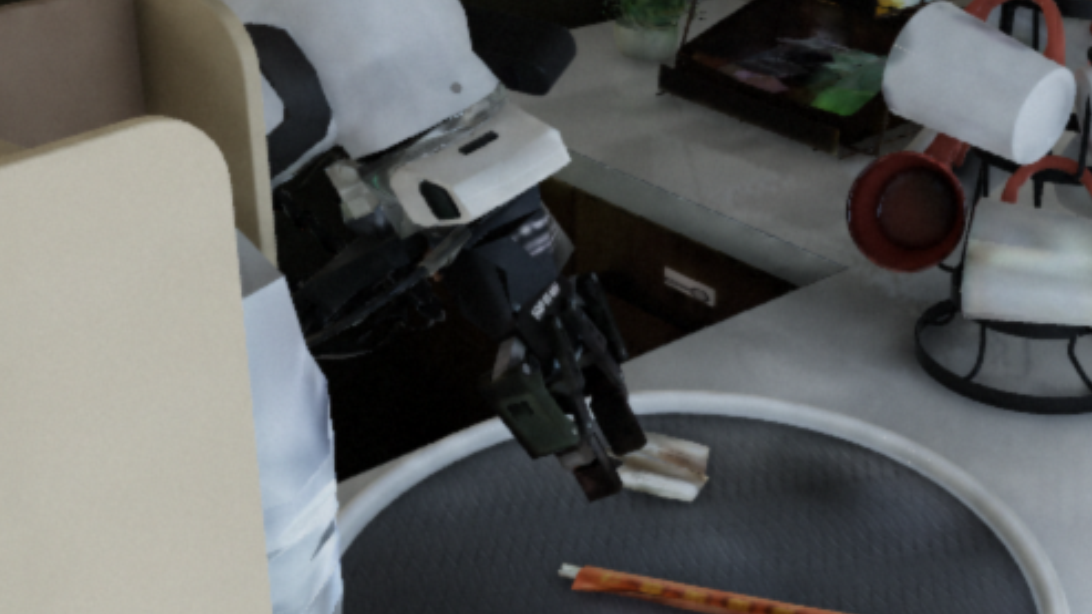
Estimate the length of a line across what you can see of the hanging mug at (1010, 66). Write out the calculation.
True size ≈ 13.0 cm
Endpoints: (904, 24), (1076, 93)
Size in pixels = sqrt((1076 - 904)^2 + (93 - 24)^2) = 185 px
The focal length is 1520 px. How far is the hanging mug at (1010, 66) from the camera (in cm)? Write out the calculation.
Distance = focal length * true size / size in pixels = 1520 * 13.0 / 185 = 106.8 cm
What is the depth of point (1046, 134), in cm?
106.9
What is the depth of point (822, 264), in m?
1.417
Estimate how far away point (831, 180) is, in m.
1.597
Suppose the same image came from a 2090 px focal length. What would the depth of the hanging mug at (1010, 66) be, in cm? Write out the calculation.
Distance = focal length * true size / size in pixels = 2090 * 13.0 / 185 = 146.9 cm
